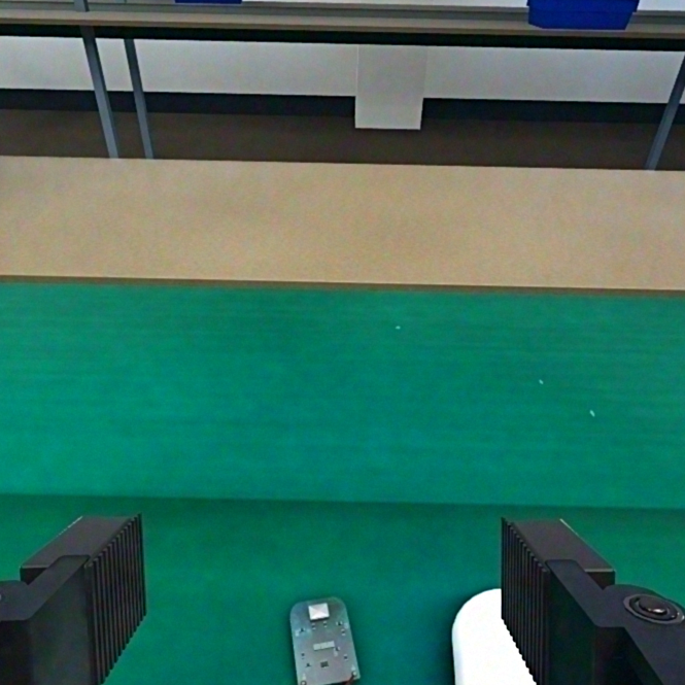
As seen in the photo, which lies farther from the camera: pixel (x=640, y=506) or pixel (x=177, y=594)?
pixel (x=640, y=506)
As seen in the photo, which lies farther from the camera: pixel (x=163, y=260) or pixel (x=209, y=601)?
pixel (x=163, y=260)
As seen in the photo, which lies farther from the camera: pixel (x=361, y=422) or pixel (x=358, y=604)?
pixel (x=361, y=422)
Distance of pixel (x=650, y=228) from camera < 0.42 m? Answer yes or no.
no
